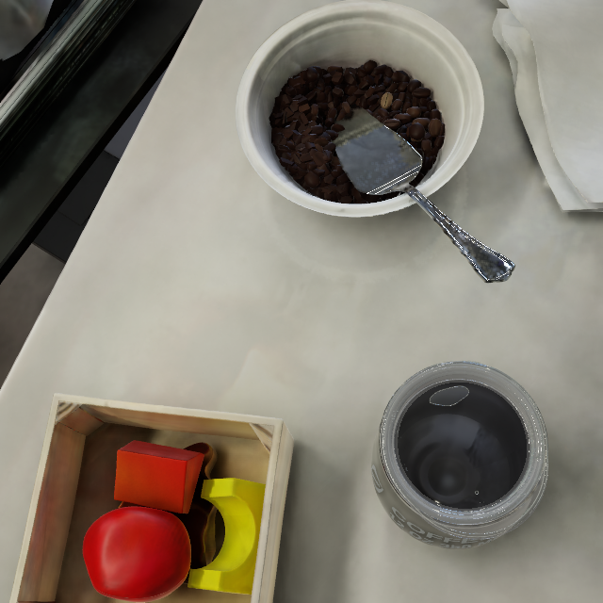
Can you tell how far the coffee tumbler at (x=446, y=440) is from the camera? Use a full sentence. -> Seen from the camera, the coffee tumbler at (x=446, y=440) lies at a depth of 43.7cm.
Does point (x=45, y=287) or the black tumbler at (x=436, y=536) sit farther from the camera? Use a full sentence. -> Seen from the camera, of point (x=45, y=287) and the black tumbler at (x=436, y=536) the further one is point (x=45, y=287).
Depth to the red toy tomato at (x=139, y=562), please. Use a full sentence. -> The red toy tomato at (x=139, y=562) lies at roughly 47.6cm from the camera.
